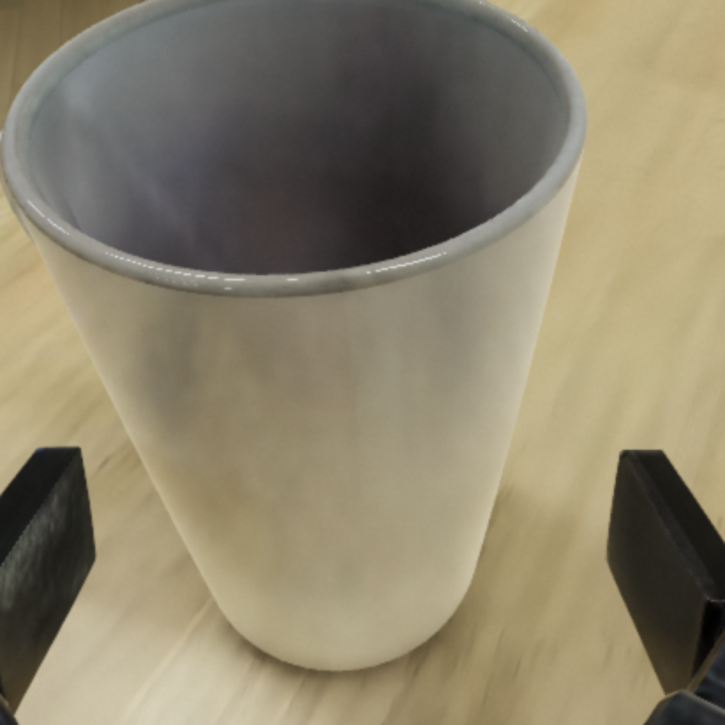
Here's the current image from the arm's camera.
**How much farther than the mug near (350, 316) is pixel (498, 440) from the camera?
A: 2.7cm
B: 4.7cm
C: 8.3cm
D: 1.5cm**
B

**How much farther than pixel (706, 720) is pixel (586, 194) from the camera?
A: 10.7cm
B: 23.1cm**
B

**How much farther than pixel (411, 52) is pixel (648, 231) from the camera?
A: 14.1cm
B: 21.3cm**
A

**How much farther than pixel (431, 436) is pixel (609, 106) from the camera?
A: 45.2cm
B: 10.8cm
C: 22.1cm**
C

